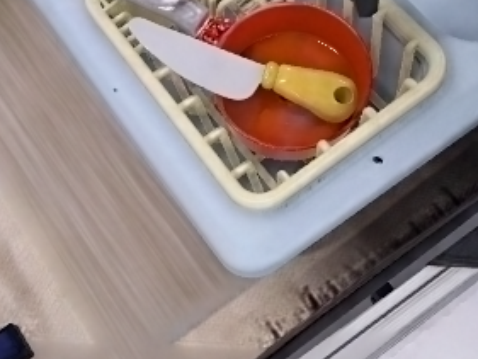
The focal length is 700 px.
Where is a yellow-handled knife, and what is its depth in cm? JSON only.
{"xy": [283, 79], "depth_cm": 38.9}
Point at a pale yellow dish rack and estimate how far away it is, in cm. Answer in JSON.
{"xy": [412, 29], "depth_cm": 36.2}
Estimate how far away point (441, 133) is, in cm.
35.1
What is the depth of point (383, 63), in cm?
40.5
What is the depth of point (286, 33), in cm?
42.0
